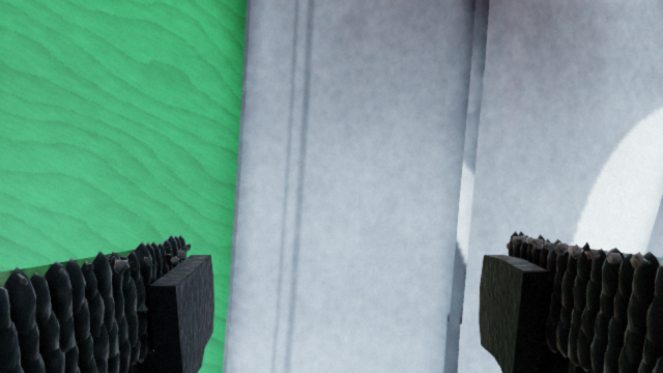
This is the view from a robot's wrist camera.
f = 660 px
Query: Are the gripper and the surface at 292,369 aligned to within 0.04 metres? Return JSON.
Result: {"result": false}
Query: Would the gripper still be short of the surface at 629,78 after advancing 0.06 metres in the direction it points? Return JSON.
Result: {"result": true}
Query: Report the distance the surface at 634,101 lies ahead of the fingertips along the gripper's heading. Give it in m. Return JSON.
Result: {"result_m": 0.120}
